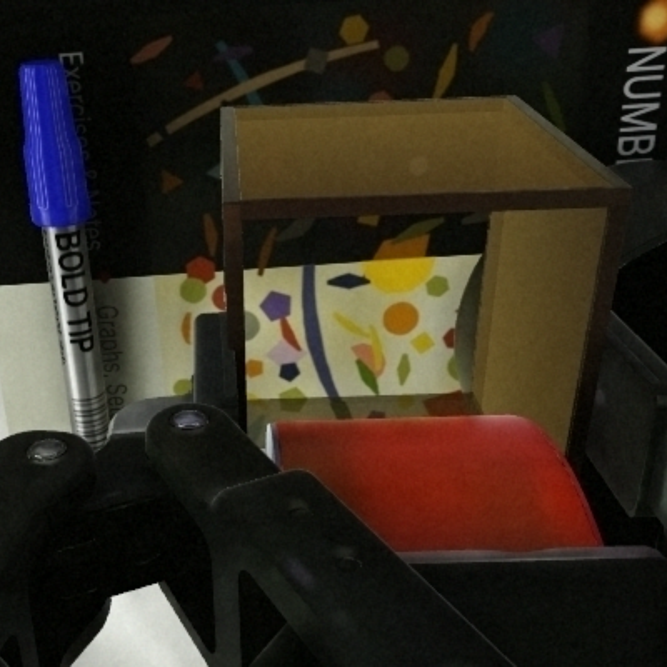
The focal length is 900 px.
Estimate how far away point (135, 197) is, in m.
0.304
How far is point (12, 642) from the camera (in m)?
0.098
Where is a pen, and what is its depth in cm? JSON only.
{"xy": [52, 172], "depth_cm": 28.1}
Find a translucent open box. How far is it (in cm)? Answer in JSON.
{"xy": [559, 344], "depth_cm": 15.6}
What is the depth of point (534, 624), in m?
0.086
